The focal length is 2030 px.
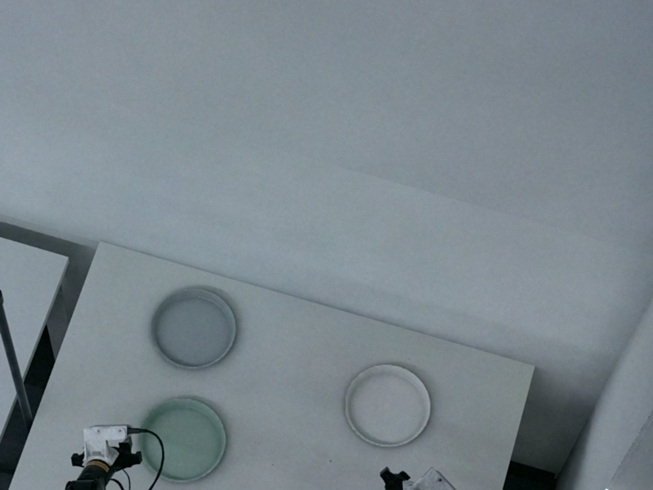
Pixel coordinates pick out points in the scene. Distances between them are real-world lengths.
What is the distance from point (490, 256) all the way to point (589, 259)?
0.214 meters

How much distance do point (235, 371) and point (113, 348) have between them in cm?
27.0

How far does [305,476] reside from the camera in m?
4.302

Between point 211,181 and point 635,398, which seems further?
point 211,181

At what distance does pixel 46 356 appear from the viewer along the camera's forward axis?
516.0 centimetres

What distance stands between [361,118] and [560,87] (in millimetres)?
440

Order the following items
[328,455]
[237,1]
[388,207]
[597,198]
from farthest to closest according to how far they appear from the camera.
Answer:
1. [328,455]
2. [388,207]
3. [597,198]
4. [237,1]

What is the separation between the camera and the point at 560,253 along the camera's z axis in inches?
152.83

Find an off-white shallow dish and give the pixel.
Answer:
(370, 399)

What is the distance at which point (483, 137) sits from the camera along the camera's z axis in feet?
11.643

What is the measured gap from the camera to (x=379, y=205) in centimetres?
391.8

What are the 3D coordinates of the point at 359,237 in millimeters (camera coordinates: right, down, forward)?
(67, -15, 4083)

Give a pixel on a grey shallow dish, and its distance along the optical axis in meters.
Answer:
[188,336], 4.411 meters

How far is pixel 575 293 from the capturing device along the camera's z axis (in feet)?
13.217

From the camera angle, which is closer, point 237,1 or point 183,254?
point 237,1

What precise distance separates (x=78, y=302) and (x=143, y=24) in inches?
41.75

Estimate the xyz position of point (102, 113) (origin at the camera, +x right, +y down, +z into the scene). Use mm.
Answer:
(-430, -252, 3906)

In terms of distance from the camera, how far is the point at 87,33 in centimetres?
362.3

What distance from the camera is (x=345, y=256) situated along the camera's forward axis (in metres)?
4.190
